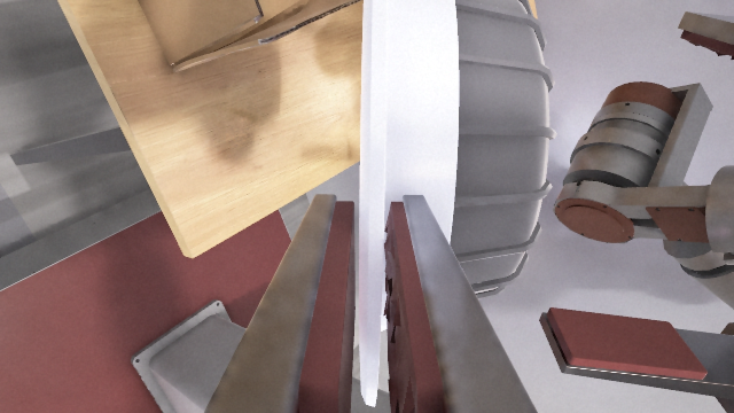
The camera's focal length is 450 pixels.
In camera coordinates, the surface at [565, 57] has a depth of 71.3 cm.
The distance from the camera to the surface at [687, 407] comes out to 86.3 cm.
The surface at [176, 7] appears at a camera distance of 27.8 cm.
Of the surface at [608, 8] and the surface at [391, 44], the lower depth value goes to the surface at [391, 44].
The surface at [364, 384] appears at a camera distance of 7.9 cm.
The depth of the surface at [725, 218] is 30.2 cm.
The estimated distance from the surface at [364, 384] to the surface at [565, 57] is 75.7 cm.
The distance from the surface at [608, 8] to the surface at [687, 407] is 75.3 cm.
